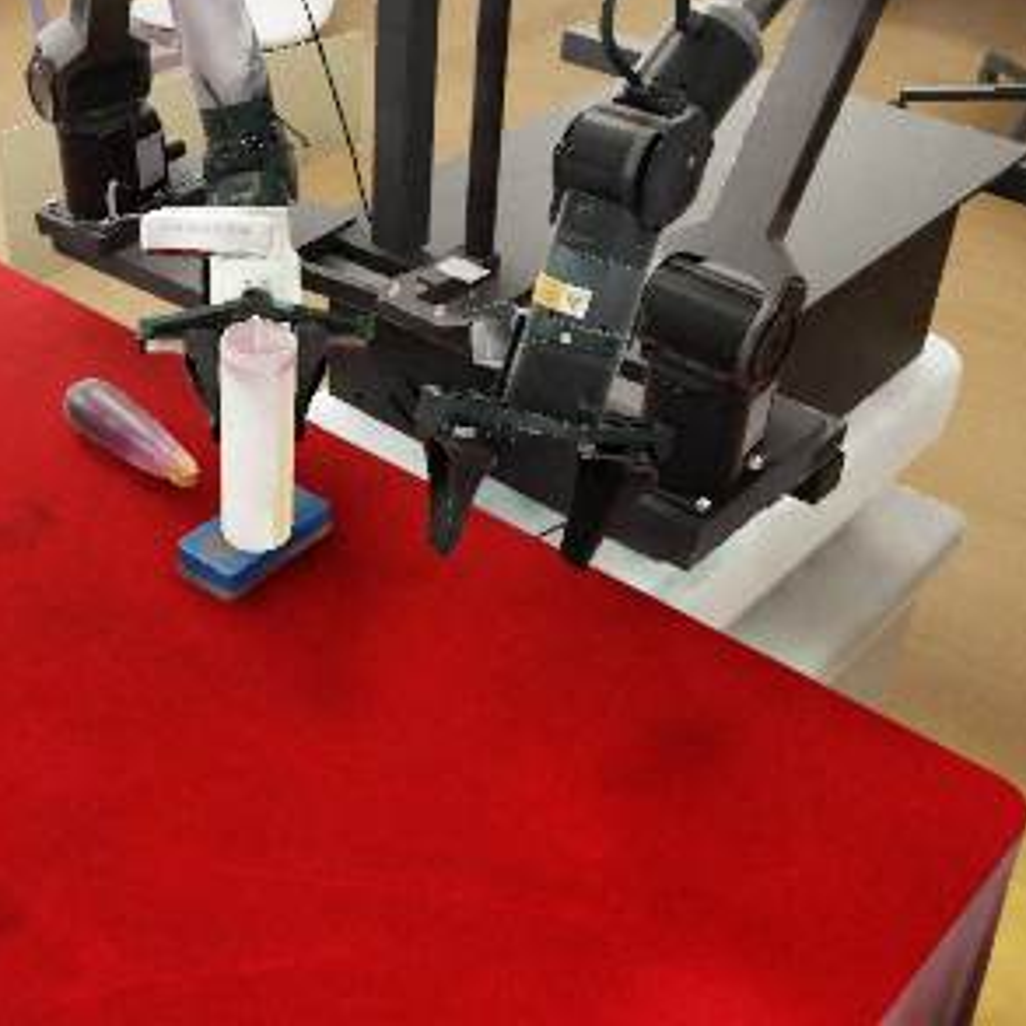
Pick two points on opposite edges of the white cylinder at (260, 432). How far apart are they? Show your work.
Physical size ≈ 4.8 cm
Edges: (221, 432), (293, 432)
Size in pixels = 293 − 221 = 72 px
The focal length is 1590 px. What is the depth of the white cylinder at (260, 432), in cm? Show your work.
Distance from the camera = focal length × physical size / size in pixels = 1590 × 4.8 / 72 = 106.0 cm
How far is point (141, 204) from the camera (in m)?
1.436
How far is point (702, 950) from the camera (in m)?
0.865
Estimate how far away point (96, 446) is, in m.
1.261
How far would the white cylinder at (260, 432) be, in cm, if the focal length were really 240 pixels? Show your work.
Distance from the camera = focal length × physical size / size in pixels = 240 × 4.8 / 72 = 16.0 cm
